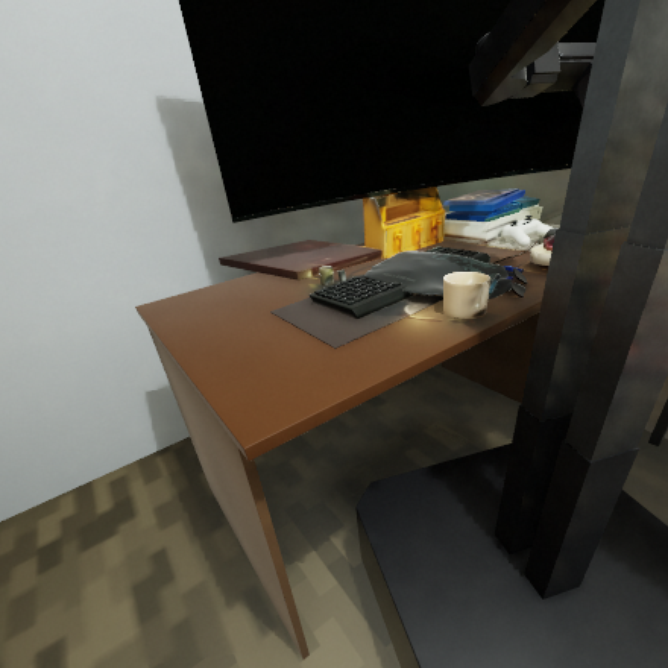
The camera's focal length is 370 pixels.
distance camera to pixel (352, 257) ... 1124 mm
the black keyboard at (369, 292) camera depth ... 823 mm
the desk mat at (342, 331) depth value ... 720 mm
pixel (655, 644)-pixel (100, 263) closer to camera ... pixel (655, 644)
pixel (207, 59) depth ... 900 mm
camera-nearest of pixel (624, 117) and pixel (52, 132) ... pixel (624, 117)
